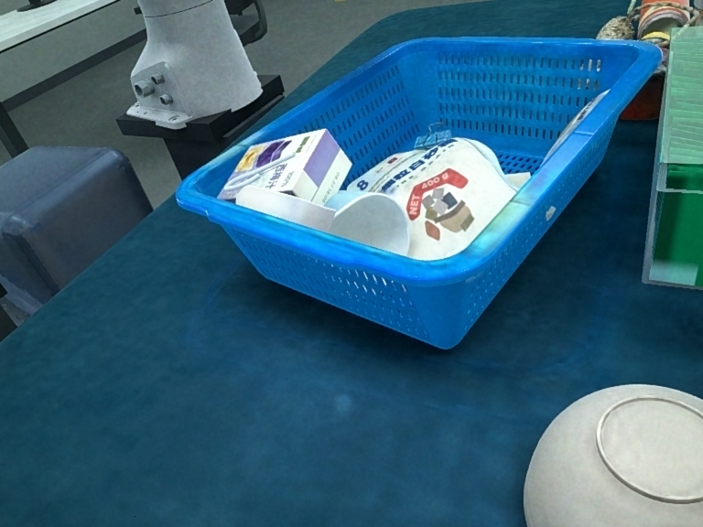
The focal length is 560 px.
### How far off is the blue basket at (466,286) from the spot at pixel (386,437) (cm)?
10.4

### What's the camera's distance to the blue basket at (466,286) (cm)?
33.2

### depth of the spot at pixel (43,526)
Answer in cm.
34.2

